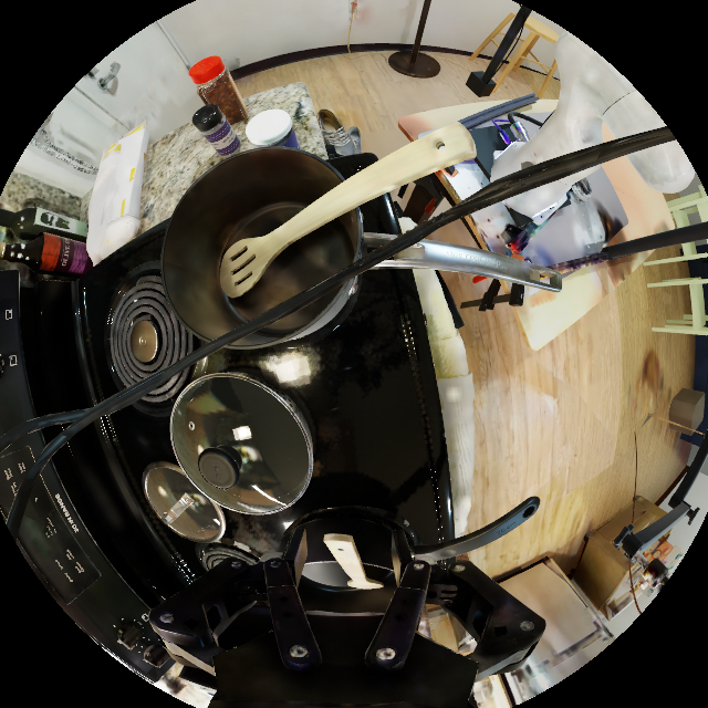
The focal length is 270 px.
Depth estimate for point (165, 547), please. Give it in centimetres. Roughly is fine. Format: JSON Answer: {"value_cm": 35}
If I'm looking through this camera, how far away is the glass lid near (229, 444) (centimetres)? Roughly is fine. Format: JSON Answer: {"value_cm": 28}
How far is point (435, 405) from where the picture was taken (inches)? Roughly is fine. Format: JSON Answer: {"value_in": 13}
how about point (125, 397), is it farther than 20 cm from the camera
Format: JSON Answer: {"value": false}
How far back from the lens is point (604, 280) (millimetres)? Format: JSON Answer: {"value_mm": 479}
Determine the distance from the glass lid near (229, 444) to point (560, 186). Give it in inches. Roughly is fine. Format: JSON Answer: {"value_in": 25}
